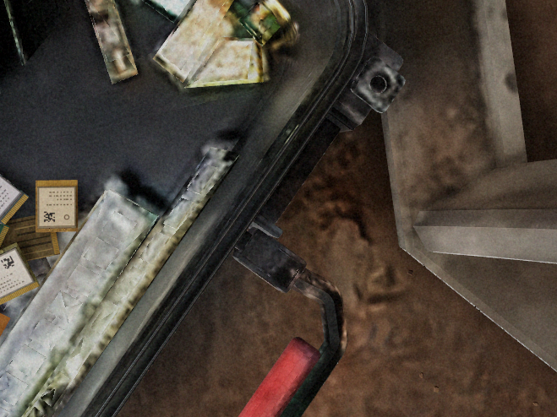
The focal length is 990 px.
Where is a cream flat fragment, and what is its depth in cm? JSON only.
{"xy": [243, 66], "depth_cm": 47.1}
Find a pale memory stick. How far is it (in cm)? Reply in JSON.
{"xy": [9, 416], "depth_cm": 44.2}
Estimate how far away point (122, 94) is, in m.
0.46
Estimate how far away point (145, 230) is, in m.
0.45
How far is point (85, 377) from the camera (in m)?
0.42
